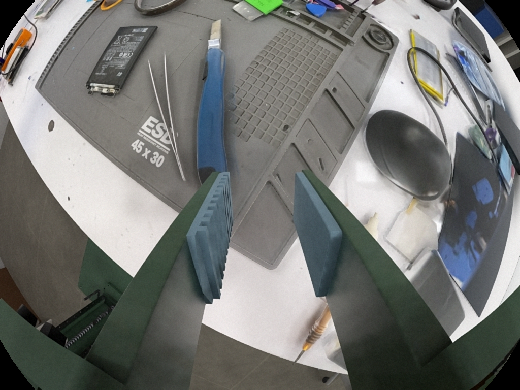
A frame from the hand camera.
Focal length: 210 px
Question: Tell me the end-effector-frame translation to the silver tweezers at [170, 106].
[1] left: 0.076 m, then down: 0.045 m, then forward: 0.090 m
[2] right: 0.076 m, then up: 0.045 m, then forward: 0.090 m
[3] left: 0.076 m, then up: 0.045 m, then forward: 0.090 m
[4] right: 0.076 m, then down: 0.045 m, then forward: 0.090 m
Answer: [3] left: 0.076 m, then up: 0.045 m, then forward: 0.090 m

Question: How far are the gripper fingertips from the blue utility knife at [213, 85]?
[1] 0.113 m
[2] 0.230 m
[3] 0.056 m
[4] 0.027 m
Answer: [1] 0.113 m

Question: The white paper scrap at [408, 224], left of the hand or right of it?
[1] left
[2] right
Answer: [2] right

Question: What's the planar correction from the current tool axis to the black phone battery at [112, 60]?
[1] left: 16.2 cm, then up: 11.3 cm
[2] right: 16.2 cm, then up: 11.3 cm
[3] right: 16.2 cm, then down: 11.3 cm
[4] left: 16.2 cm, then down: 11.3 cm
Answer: [1] left: 16.2 cm, then up: 11.3 cm

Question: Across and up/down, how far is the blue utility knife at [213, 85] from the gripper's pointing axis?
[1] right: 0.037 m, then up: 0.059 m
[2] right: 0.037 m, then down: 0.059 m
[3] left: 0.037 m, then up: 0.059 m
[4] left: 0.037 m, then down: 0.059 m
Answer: [3] left: 0.037 m, then up: 0.059 m

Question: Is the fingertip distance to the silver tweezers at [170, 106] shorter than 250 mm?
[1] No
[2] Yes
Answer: [2] Yes

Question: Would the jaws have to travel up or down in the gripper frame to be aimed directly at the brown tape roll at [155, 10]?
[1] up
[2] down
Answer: [1] up

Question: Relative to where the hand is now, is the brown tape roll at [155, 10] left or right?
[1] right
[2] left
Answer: [2] left

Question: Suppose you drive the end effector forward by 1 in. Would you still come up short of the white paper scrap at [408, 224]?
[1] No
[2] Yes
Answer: [2] Yes

